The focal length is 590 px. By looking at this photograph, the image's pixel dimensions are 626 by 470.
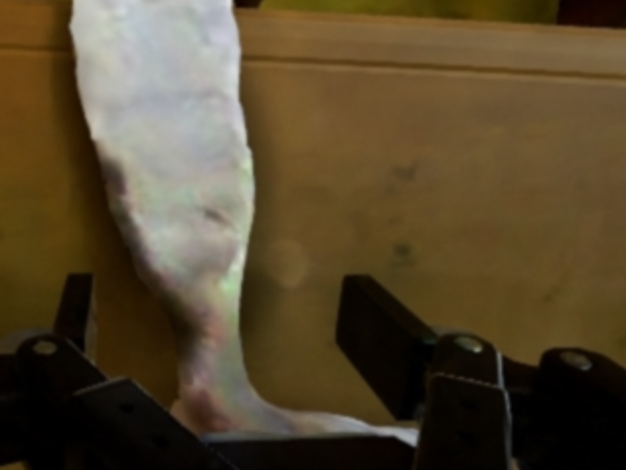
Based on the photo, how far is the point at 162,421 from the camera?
8.4cm

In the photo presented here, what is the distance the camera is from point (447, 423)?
0.319 feet

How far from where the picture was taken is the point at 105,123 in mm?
147

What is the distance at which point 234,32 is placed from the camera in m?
0.157

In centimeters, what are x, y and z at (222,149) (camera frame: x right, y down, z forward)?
(-2.6, -2.3, 15.8)

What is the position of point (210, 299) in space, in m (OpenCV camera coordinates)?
(-0.029, 0.017, 0.156)

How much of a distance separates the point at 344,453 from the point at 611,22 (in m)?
0.547

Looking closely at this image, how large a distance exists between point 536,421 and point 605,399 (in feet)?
0.044

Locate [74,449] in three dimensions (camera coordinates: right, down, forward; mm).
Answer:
(-38, 34, 87)

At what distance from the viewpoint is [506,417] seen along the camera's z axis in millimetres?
102

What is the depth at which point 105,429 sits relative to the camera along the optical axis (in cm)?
7.9

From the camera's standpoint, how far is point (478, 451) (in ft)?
0.301

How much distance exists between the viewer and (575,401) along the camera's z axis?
0.128m

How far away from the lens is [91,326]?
126mm
